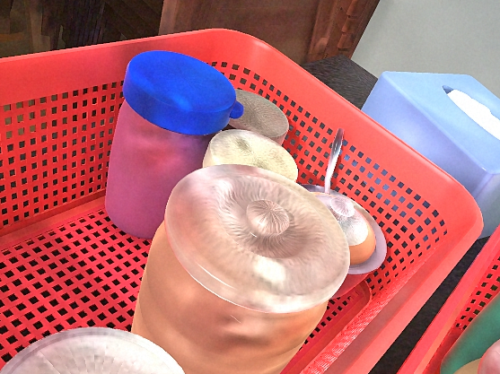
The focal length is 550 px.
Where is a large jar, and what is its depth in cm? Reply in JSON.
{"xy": [227, 324], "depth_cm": 21.2}
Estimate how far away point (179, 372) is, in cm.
22.0
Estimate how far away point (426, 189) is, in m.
0.349
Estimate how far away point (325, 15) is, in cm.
124.4
